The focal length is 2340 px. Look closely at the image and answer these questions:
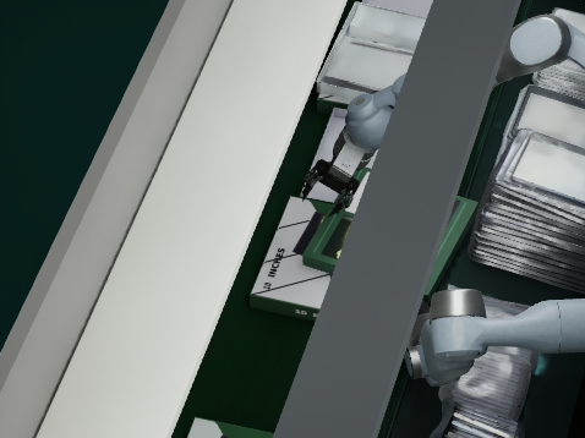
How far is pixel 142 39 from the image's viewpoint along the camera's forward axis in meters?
5.024

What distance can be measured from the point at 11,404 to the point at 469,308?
2.572ft

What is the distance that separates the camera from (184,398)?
3701mm

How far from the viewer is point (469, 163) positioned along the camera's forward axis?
4.760 meters

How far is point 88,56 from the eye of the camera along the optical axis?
16.370ft

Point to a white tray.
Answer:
[408,34]

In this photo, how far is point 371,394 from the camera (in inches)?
117.94

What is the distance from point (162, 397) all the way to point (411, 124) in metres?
0.664

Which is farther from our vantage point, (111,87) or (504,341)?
(111,87)

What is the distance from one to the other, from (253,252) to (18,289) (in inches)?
18.27

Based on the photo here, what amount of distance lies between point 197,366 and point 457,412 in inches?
28.20

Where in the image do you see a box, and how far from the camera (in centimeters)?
(323, 105), 484.8 centimeters

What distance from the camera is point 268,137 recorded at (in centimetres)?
407.2

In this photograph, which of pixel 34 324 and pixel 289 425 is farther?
pixel 34 324

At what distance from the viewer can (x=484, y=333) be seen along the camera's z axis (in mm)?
3813

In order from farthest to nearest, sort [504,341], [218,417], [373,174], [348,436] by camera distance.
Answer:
[218,417] → [504,341] → [373,174] → [348,436]

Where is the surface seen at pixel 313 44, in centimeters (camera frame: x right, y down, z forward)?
(3.9, -31.5, 423.1)

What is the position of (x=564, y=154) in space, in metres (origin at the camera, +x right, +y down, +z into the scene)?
(0.528, -0.125, 4.545)

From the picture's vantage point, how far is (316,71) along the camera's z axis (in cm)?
420.2
